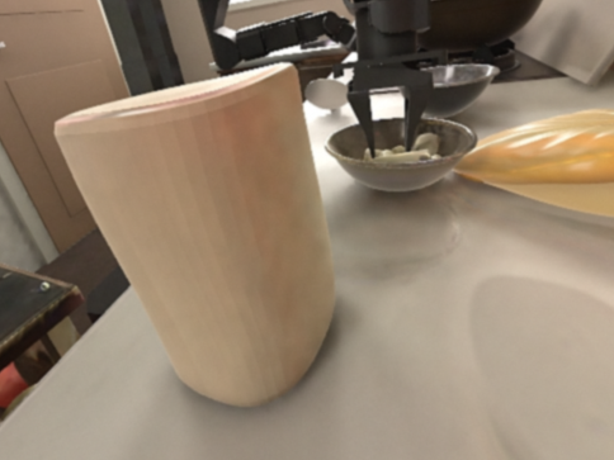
closer to camera (pixel (302, 155) vs pixel (4, 136)) - pixel (302, 155)
depth of the beige column at (217, 249) - 13 centimetres
pixel (150, 115) camera distance - 10 centimetres
distance camera to pixel (220, 34) - 93 centimetres
3D distance between the beige column at (217, 249) and pixel (150, 115) - 5 centimetres
pixel (190, 352) range from camera - 18 centimetres
